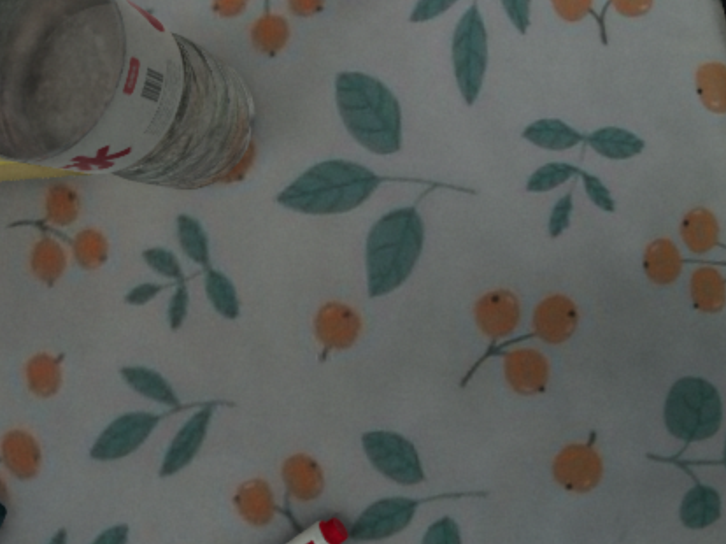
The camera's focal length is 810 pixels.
I want to know how far the point at (625,413) is from the camera. Use a full sentence. Answer: The camera sees the point at (625,413) at a depth of 36.2 cm.
Estimate how far the point at (325,471) lies from the clear water bottle seen at (99,51) in the physical scene. Use a full sentence. Answer: The Euclidean distance from the clear water bottle seen at (99,51) to the point at (325,471) measures 23.5 cm.
what is distance between the point at (483,309) and the point at (242,383)
Use a full sentence. Answer: The actual distance between the point at (483,309) and the point at (242,383) is close to 12.2 cm.
Estimate the distance between the camera and the point at (242,383). Use a full sentence. Answer: From the viewpoint of this photo, the point at (242,383) is 39.3 cm away.
camera distance: the clear water bottle seen at (99,51) less than the point at (325,471)? Answer: yes
Give me the range from the camera to the point at (20,462). Use a full sentence. Answer: The depth of the point at (20,462) is 41.4 cm.
How far is the point at (611,400) away from the point at (625,413)? Use a full sentence. Answer: As the crow flies, the point at (611,400) to the point at (625,413) is 0.9 cm.
How far is the point at (483,309) from me, looking through this camera? Use a full sentence. Answer: The camera sees the point at (483,309) at a depth of 37.4 cm.
